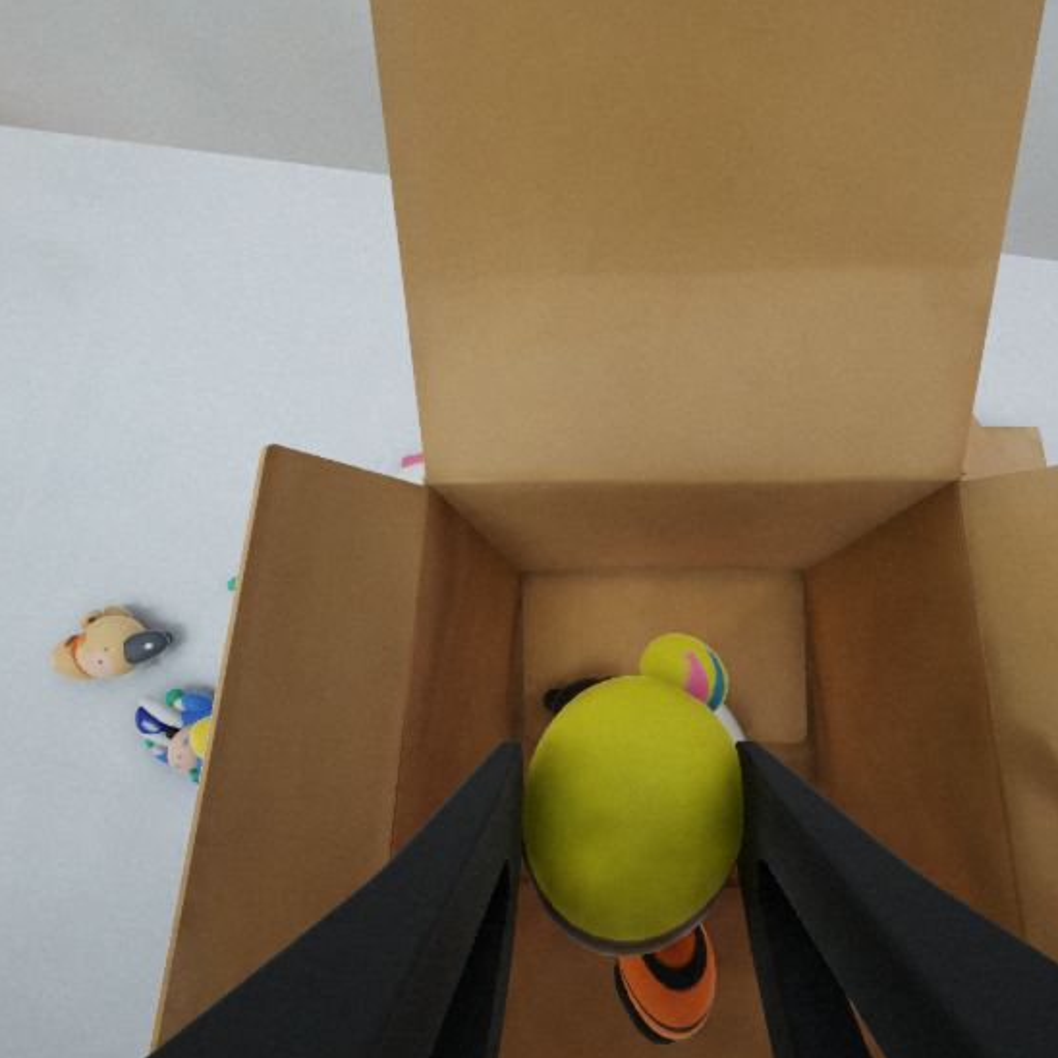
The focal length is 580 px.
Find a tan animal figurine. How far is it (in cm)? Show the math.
Location: (130, 647)
Edges: (88, 612), (126, 673)
Apparent size = √((126 − 88)² + (673 − 612)²) = 72 px
True size ≈ 4.0 cm
Distance from the camera = focal length × true size ÷ apparent size = 580 × 4.0 ÷ 72 = 32.2 cm
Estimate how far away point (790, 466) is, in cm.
16.4
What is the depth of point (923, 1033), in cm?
3.8
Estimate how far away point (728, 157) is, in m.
0.141
